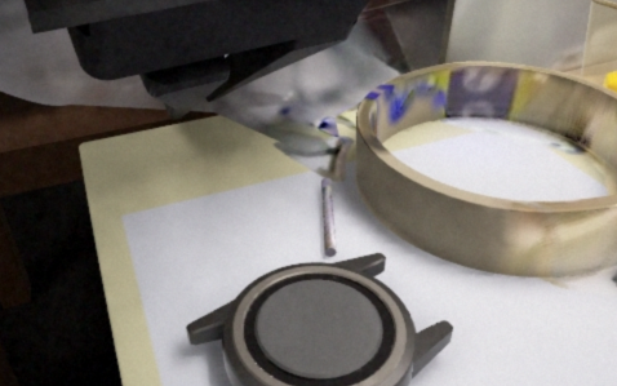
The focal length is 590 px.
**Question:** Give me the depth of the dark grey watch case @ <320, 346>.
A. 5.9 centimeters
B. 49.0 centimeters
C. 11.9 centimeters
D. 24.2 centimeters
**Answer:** C. 11.9 centimeters

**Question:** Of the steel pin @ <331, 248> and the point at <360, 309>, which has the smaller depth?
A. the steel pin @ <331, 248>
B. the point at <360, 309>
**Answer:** B. the point at <360, 309>

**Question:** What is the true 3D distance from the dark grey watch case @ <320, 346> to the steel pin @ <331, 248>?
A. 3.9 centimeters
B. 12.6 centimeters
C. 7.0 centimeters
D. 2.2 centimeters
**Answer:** A. 3.9 centimeters

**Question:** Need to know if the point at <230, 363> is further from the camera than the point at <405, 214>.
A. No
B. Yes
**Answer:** A. No

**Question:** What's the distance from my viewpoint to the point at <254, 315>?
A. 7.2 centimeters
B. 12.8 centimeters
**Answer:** B. 12.8 centimeters

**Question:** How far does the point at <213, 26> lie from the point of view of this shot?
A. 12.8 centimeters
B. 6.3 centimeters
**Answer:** A. 12.8 centimeters

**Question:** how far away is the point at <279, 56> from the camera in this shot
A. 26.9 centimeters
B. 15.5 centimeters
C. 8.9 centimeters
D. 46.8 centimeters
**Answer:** B. 15.5 centimeters

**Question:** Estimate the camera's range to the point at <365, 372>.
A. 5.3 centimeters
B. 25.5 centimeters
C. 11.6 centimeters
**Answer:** C. 11.6 centimeters

